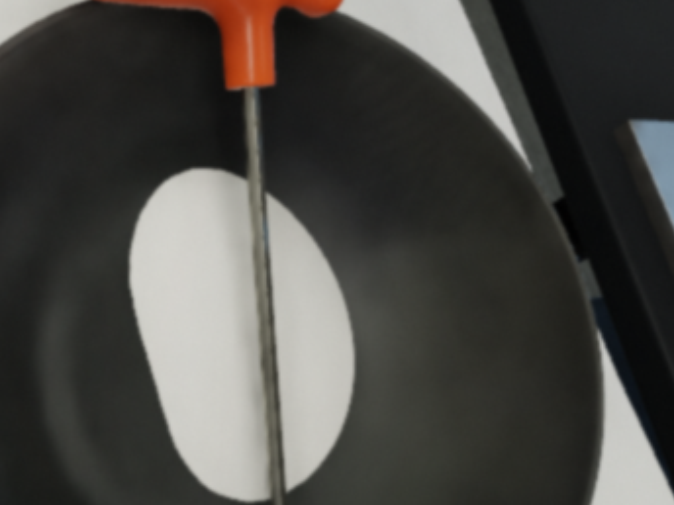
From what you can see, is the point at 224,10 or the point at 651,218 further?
the point at 651,218

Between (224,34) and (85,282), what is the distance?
0.259 feet

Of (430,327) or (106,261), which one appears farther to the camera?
(430,327)

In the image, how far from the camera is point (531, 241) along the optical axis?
0.755 ft

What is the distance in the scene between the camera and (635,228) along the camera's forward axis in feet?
1.502

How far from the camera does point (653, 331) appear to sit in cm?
43.3

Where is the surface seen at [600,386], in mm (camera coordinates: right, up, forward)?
(66, -34, 207)

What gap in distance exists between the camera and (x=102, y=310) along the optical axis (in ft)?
0.732

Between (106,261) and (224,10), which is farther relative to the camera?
(106,261)

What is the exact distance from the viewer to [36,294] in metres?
0.211

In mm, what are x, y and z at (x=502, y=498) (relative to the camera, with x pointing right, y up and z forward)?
(43, -64, 213)

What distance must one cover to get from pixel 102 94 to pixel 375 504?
13.5 cm

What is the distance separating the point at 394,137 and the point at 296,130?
30 millimetres

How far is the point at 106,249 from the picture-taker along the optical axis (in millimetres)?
228

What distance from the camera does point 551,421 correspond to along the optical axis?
8.48 inches

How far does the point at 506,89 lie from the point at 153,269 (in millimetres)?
1668

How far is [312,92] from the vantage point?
24.0 cm
